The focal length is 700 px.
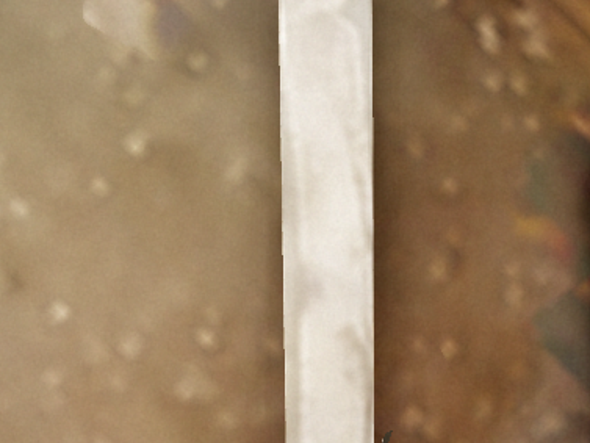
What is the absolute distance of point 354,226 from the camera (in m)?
0.09

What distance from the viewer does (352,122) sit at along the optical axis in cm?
9.0

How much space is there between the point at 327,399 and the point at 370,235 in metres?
0.02

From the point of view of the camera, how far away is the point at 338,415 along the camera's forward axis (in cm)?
9.0

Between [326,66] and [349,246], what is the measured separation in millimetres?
24

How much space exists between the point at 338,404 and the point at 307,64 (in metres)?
0.04

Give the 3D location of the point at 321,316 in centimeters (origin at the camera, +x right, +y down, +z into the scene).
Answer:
(0.3, 1.2, 9.0)

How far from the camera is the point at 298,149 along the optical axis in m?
0.09

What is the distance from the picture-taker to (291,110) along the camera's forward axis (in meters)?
0.09

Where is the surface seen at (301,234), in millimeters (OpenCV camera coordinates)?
(1, 2, 91)

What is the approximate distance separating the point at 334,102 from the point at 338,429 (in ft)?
0.14

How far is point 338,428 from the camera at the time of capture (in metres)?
0.09

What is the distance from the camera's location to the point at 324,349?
9.0cm

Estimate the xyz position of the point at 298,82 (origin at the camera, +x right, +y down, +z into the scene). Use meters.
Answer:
(0.000, -0.018, 0.091)

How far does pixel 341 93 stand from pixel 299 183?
13 mm

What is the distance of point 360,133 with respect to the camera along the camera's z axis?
0.09 m

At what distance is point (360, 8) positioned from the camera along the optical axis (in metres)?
0.09
